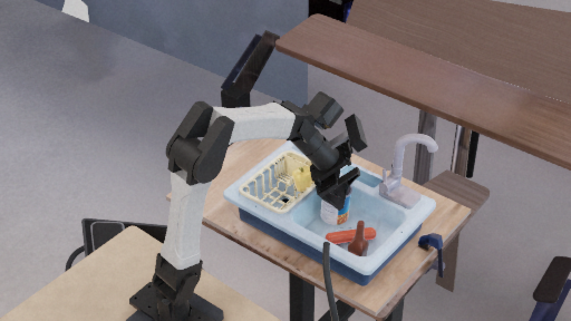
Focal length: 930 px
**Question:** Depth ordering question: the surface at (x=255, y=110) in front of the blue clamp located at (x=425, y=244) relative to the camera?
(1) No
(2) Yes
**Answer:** 2

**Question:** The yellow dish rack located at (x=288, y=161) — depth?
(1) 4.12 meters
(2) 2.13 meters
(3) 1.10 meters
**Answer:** 2

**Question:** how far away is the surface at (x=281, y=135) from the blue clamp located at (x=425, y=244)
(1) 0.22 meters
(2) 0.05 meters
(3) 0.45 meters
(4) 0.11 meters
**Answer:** 3

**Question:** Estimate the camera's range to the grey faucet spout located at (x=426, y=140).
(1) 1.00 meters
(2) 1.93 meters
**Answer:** 2

